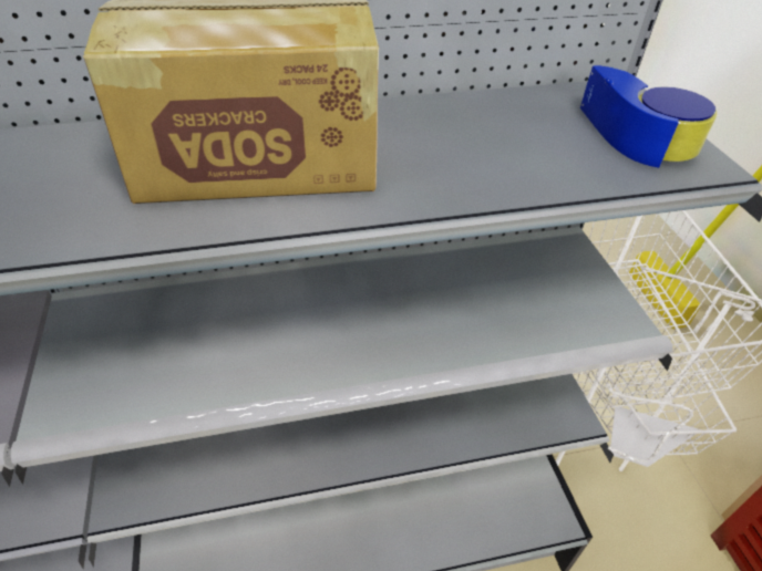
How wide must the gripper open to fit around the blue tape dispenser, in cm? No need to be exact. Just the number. 9
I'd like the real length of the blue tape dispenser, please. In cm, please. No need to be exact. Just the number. 16
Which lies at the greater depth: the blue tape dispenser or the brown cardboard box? blue tape dispenser
